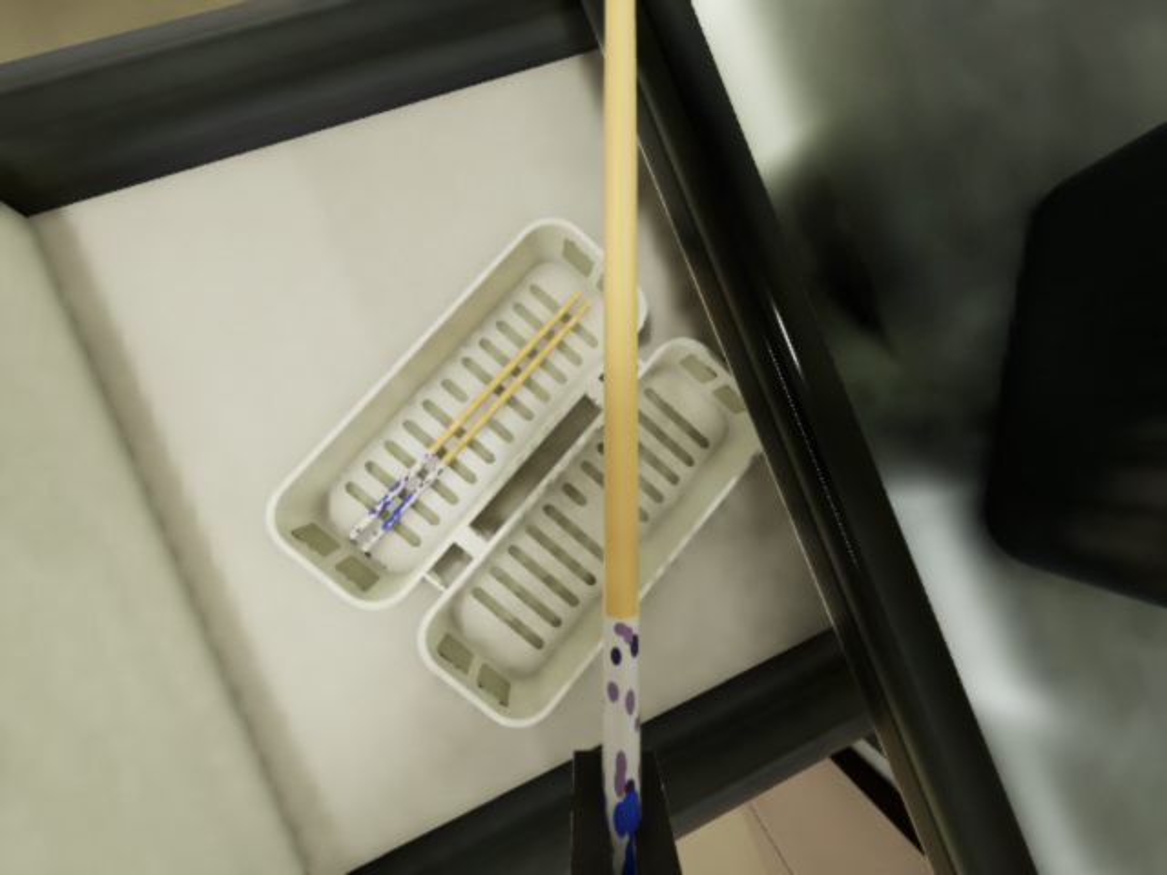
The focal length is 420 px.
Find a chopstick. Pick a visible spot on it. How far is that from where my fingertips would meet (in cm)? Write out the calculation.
Where the fingertips would meet: at (614, 793), depth ~ 8.9 cm
Chopstick: at (522, 376), depth ~ 29.9 cm
Forward = object depth - fingertip depth = 29.9 - 8.9 = 21.0 cm
Right of the fingertips ~ -5.0 cm
Down from the fingertips ~ -11.8 cm
Distance = sqrt(forward**2 + right**2 + down**2) = sqrt(21.0**2 + (-5.0)**2 + (-11.8)**2) = 24.6 cm
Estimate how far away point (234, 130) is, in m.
0.280
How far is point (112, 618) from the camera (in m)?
0.232
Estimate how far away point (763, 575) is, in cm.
32.7
